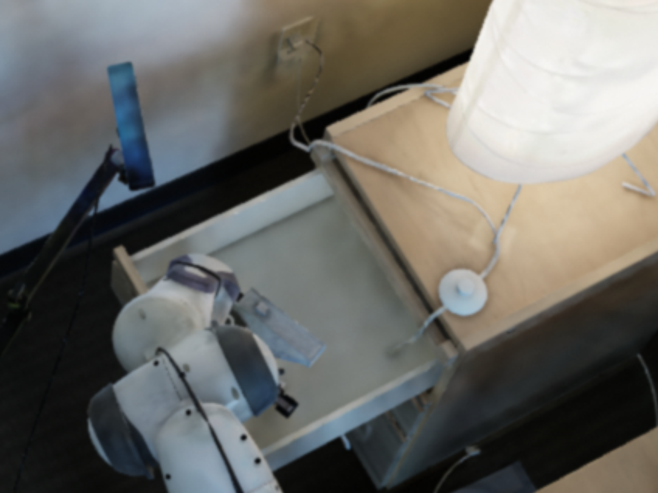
the white lamp foot switch at [469, 287] camera range (m) ... 2.57
pixel [292, 261] distance from viewpoint (m) ... 2.79
pixel [413, 196] camera depth (m) ... 2.66
pixel [103, 90] depth from viewpoint (m) ... 2.88
distant one of pixel [50, 406], pixel [460, 360] ... pixel [50, 406]
distance from camera to pixel [432, 465] (m) ... 3.26
